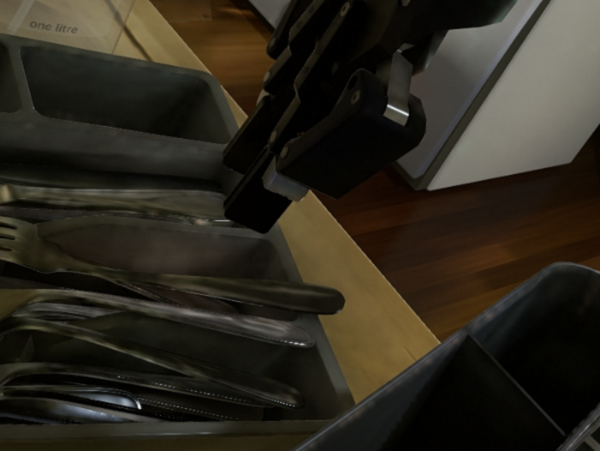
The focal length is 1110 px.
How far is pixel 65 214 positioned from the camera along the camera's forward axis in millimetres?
532

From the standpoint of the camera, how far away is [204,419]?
0.509m

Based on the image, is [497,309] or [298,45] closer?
[497,309]

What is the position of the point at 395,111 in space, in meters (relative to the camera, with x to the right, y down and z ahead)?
(0.033, -0.039, 0.377)

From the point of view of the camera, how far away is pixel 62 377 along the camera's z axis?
1.546 ft

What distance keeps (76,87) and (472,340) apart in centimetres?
31.7

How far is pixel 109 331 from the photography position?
47.4cm

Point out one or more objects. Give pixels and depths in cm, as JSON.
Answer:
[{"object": "knife", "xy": [163, 203], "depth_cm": 56.9}, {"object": "metal fork", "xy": [40, 250], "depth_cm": 50.3}]

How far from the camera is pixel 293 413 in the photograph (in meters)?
0.521

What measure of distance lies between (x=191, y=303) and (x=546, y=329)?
6.95 inches

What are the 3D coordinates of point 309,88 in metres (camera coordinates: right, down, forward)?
(0.004, -0.051, 0.416)

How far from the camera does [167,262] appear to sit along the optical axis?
1.791ft

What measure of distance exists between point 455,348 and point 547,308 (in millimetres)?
88

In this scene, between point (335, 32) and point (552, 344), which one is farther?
point (552, 344)

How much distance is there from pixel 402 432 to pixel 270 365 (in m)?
0.126

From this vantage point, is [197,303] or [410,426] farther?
[197,303]

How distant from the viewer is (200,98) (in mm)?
645

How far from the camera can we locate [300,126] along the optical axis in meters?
0.424
